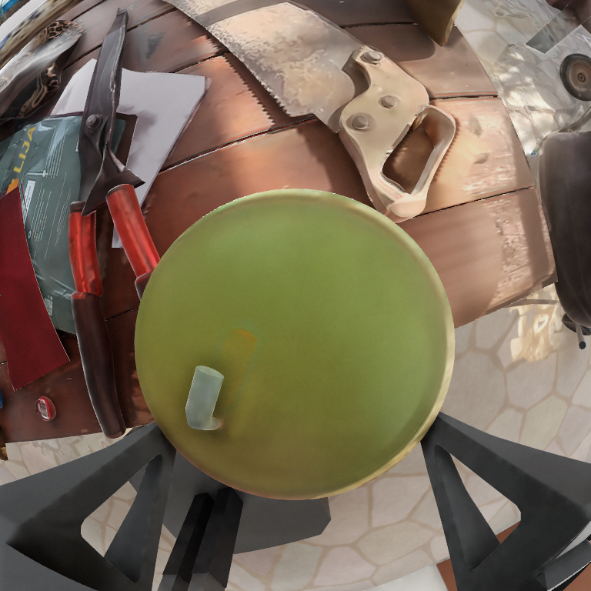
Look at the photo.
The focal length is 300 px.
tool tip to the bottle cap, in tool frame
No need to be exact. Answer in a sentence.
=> The bottle cap is 29 cm left, 13 cm down and 12 cm forward.
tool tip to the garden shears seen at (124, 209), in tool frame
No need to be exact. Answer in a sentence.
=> The garden shears are 12 cm left, 8 cm up and 12 cm forward.
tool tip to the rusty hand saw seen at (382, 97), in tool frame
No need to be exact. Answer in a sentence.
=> The rusty hand saw is 7 cm right, 17 cm up and 16 cm forward.
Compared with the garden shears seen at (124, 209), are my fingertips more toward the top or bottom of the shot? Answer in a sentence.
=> The fingertips are closer to the bottom edge than the garden shears seen at (124, 209).
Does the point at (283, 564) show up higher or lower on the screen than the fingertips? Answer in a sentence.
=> The point at (283, 564) is lower in the photo.
